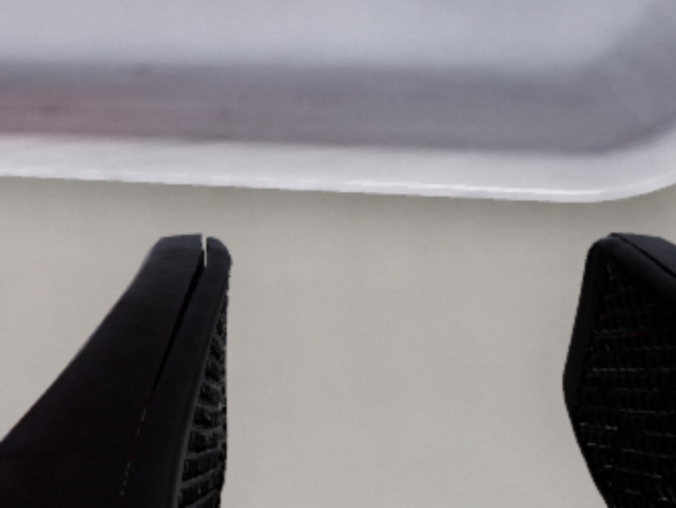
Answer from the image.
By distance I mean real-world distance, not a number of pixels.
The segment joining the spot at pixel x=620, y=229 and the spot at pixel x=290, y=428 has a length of 6.4 cm.
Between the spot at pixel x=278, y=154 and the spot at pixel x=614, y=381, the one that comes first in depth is the spot at pixel x=614, y=381.
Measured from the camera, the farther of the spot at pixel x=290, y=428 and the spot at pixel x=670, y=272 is the spot at pixel x=290, y=428.
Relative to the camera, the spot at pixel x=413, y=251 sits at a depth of 13.7 cm.
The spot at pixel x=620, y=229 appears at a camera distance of 13.4 cm.
